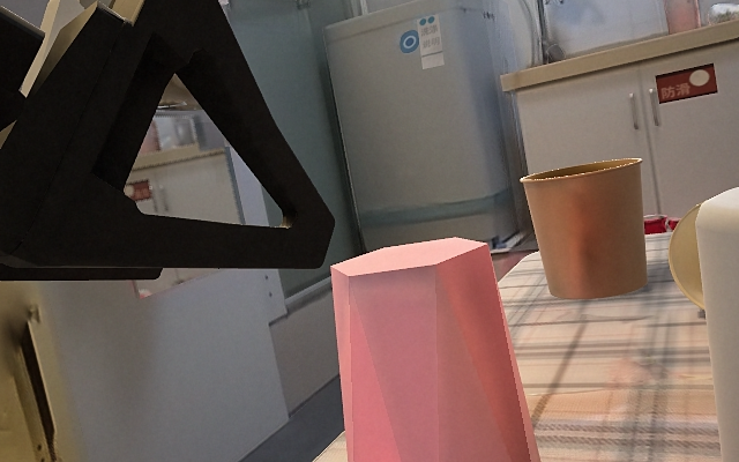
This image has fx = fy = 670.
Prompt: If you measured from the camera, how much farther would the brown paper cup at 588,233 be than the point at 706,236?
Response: around 12.0 inches

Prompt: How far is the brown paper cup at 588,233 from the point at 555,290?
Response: around 2.2 inches

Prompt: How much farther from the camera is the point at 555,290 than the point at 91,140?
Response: around 15.5 inches

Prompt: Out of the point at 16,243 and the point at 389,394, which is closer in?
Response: the point at 16,243

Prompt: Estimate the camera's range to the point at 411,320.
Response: around 7.7 inches

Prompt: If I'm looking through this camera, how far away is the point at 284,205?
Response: around 6.5 inches

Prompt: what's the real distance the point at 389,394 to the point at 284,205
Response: around 2.8 inches

